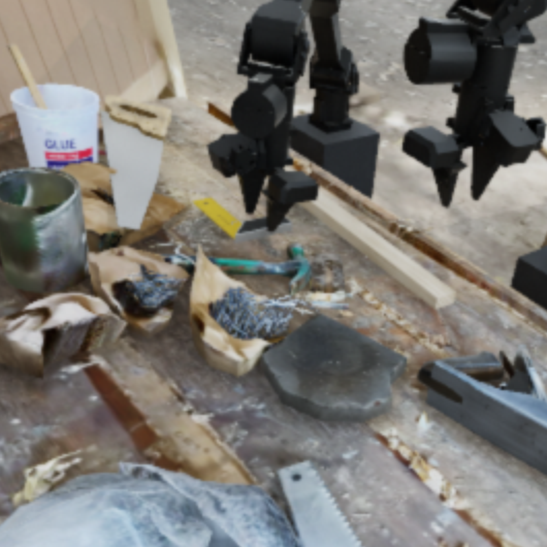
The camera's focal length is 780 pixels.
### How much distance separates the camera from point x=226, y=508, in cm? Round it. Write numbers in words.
sixty-nine centimetres

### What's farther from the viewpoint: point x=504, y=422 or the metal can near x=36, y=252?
the metal can near x=36, y=252

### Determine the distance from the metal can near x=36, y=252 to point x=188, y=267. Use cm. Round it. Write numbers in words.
eighteen centimetres

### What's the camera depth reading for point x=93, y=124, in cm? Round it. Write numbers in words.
one hundred twenty-nine centimetres

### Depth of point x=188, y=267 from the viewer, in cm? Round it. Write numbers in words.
one hundred seven centimetres

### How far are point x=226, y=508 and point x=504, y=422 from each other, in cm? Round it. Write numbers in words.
thirty-one centimetres

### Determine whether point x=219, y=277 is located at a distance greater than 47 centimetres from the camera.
yes

